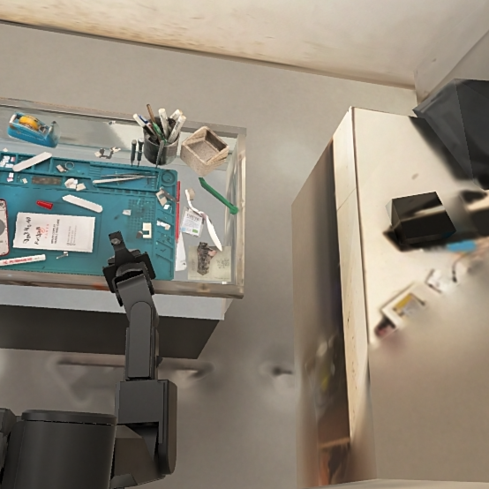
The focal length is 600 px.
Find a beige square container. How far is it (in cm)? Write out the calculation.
Location: (203, 151)
Edge pixels: (188, 137), (219, 165)
Size in the image = √((219 − 188)² + (165 − 137)²) = 42 px
Physical size ≈ 11.3 cm
Depth = focal length × physical size / size in the image = 600 × 11.3 / 42 = 161.4 cm
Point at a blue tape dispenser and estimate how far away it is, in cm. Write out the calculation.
Location: (40, 133)
Edge pixels: (9, 123), (59, 136)
Size in the image = √((59 − 9)² + (136 − 123)²) = 52 px
Physical size ≈ 12.0 cm
Depth = focal length × physical size / size in the image = 600 × 12.0 / 52 = 138.5 cm
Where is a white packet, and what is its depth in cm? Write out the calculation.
Location: (74, 228)
Edge pixels: (15, 229), (93, 234)
Size in the image = √((93 − 15)² + (234 − 229)²) = 78 px
Physical size ≈ 17.4 cm
Depth = focal length × physical size / size in the image = 600 × 17.4 / 78 = 133.8 cm
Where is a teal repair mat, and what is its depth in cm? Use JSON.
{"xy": [27, 194], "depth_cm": 145.1}
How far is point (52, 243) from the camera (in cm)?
141.0
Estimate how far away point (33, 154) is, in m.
1.490
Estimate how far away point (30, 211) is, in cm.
143.5
